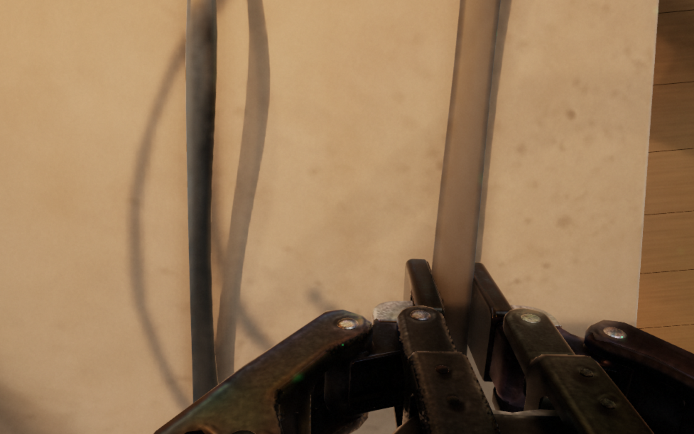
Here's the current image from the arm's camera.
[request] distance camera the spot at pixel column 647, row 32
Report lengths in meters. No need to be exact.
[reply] 0.18 meters from the camera.
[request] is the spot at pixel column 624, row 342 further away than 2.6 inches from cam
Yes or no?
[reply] yes
